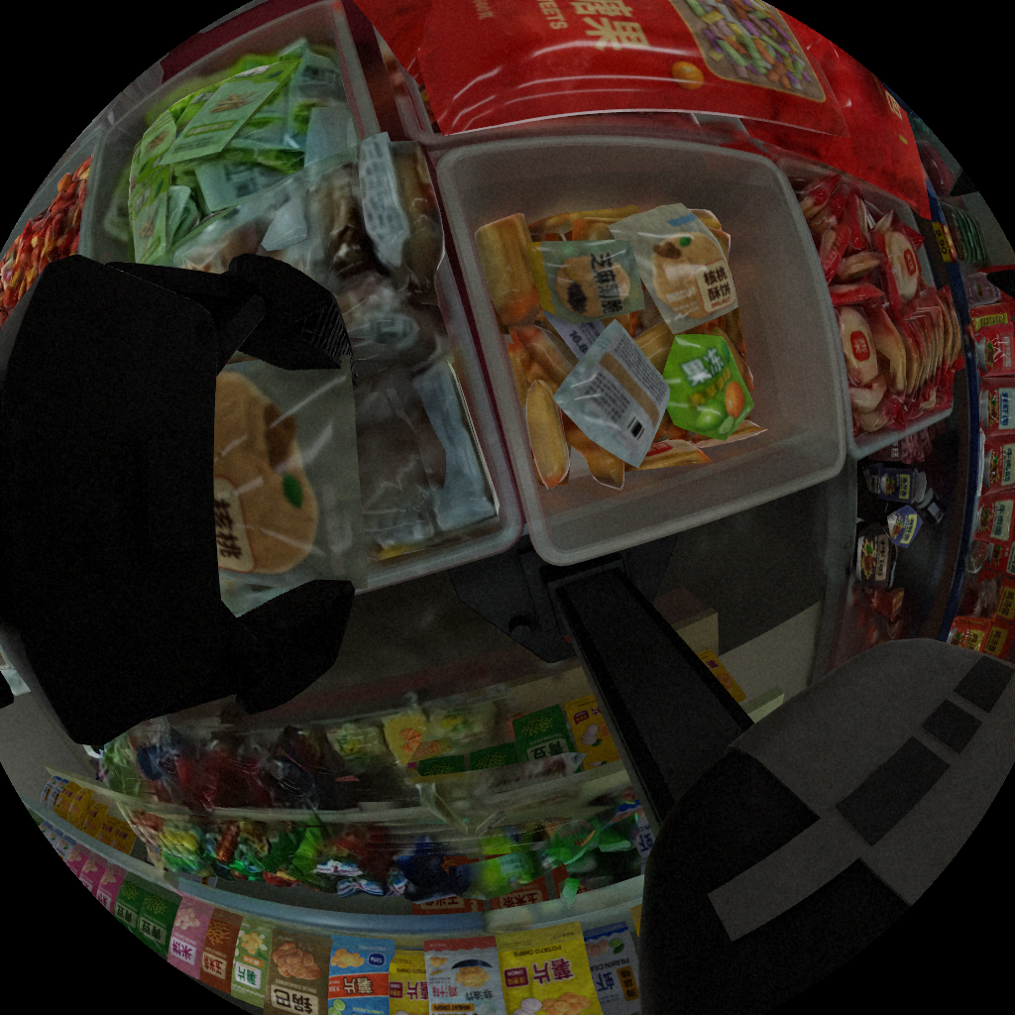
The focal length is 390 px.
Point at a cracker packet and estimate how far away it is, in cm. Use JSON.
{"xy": [889, 356], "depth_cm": 22.8}
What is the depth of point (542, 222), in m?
0.279
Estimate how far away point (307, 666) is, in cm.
12.1
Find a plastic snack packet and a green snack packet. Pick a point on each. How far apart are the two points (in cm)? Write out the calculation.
Plastic snack packet: at (462, 470), depth ≈ 22.5 cm
Green snack packet: at (709, 374), depth ≈ 30.3 cm
Offset across the image ≈ 22.8 cm
Depth offset = 30.3 - 22.5 = 7.8 cm
Total distance = √(offset across the image² + depth offset²) = √(22.8² + 7.8²) = 24.1 cm
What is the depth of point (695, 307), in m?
0.281
